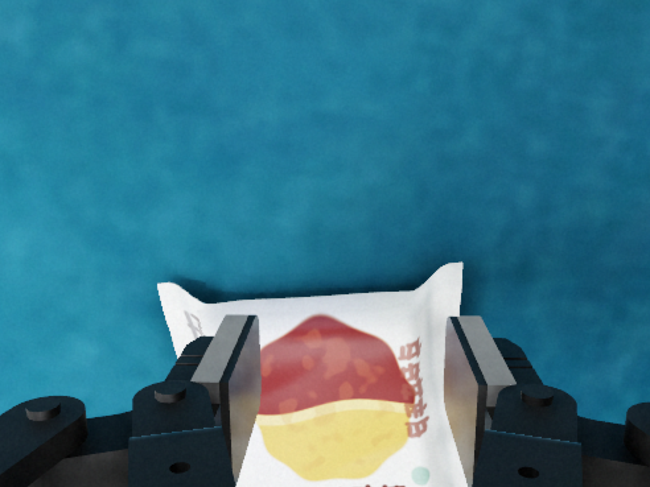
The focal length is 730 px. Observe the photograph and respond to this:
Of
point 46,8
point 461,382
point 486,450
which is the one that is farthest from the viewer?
point 46,8

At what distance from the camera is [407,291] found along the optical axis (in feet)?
0.792

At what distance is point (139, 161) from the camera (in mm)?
234

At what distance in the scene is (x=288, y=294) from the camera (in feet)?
0.799

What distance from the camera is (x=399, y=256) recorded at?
0.782 feet

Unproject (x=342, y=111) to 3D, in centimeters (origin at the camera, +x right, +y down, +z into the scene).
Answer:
(0.6, -4.1, 22.7)

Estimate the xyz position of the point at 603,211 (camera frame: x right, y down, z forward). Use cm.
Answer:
(8.8, -1.0, 23.2)

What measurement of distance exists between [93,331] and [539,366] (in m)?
0.153

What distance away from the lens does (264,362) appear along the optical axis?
225mm

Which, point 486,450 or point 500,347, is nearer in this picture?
point 486,450

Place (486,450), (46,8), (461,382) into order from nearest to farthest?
(486,450), (461,382), (46,8)

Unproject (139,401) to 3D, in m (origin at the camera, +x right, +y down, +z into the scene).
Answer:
(-0.029, 0.025, 0.114)

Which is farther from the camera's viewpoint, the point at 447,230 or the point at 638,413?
the point at 447,230

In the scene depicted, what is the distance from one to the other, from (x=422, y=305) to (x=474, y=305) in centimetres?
2.5

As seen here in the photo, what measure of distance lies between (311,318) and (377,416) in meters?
0.037

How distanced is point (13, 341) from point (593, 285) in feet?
0.647

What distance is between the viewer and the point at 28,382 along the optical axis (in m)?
0.256

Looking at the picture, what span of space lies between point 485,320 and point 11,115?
167 millimetres

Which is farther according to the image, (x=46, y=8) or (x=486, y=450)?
(x=46, y=8)

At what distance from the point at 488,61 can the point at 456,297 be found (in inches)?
2.87

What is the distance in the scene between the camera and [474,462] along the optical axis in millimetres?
126

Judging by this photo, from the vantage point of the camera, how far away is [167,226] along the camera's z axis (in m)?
0.239

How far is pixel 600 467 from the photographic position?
10.7 centimetres
